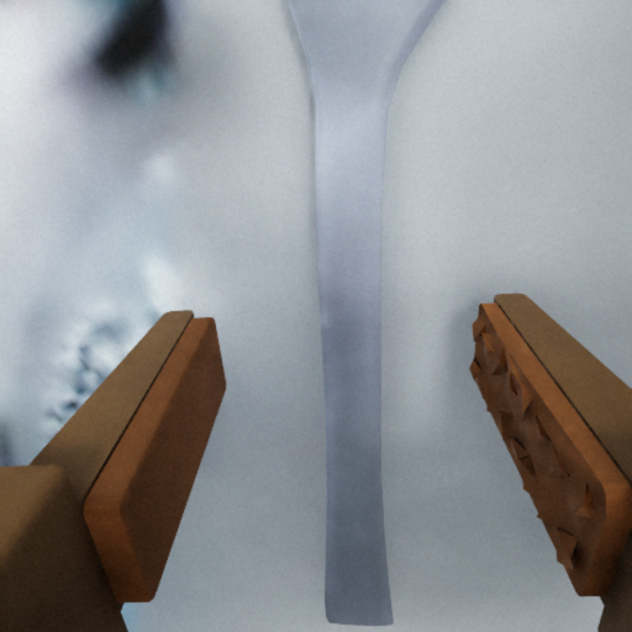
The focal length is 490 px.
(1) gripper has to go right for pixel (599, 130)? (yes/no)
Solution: yes
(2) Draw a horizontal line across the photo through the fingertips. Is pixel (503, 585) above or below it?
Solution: below
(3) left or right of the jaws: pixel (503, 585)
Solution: right
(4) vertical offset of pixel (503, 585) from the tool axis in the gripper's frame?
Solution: down: 6.0 cm
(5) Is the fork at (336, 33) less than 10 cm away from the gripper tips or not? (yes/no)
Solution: yes
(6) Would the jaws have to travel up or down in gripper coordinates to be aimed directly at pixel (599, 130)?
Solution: up
